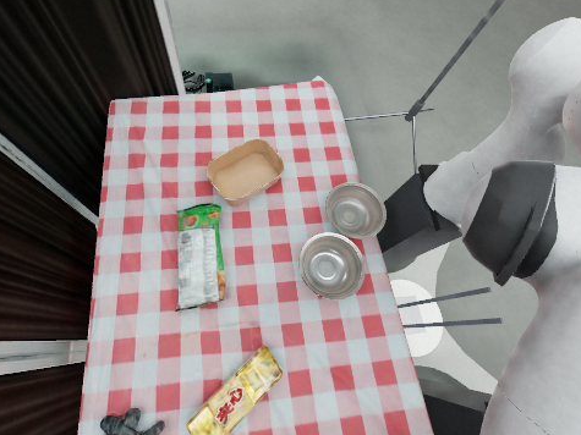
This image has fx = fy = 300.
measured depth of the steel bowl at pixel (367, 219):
698 millimetres
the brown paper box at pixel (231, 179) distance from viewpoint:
677 millimetres
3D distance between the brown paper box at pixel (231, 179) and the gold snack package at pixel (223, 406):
440 millimetres
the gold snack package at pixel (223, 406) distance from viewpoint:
485 millimetres
